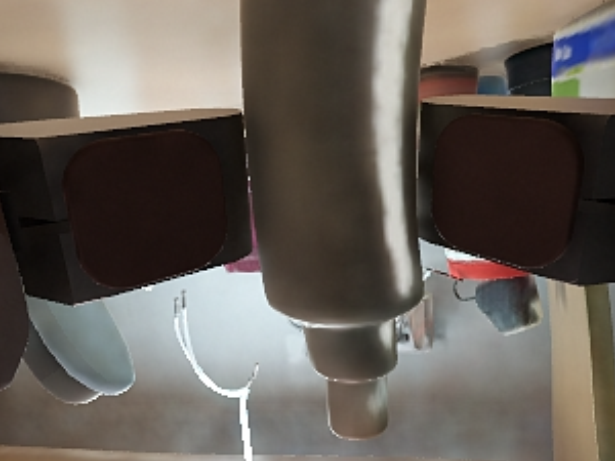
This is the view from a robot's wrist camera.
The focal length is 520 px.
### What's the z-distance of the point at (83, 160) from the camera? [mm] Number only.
92

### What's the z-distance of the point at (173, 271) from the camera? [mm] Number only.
108

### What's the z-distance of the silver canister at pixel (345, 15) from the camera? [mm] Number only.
104

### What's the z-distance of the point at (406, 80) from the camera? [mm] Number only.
118

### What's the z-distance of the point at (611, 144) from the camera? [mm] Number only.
93

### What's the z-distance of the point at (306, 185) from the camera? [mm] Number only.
109

